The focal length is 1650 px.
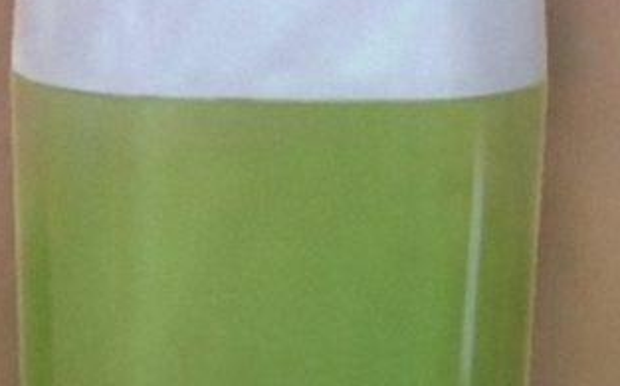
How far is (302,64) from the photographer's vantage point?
0.269 ft

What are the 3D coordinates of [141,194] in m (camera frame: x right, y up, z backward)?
(-0.009, 0.000, -0.084)

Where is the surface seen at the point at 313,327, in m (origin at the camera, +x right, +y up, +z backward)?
(0.000, -0.007, -0.086)

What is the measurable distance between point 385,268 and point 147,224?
0.041 feet

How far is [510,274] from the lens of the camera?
0.088 meters

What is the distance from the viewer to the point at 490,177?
0.086m

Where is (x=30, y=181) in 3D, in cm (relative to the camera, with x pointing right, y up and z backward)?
(-1.5, 0.1, -8.7)

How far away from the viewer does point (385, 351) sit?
0.086 m

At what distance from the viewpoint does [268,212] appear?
0.275 feet

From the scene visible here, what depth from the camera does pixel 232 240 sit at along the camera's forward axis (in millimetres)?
84

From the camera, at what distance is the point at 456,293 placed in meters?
0.086

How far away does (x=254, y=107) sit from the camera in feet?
0.270

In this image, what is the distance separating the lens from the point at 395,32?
0.082m
